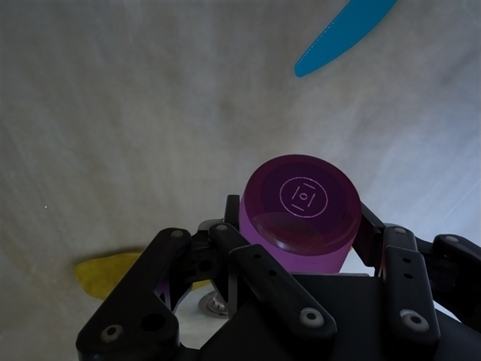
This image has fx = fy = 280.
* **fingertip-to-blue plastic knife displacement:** 3.3 cm right / 10.2 cm up / 2.2 cm forward
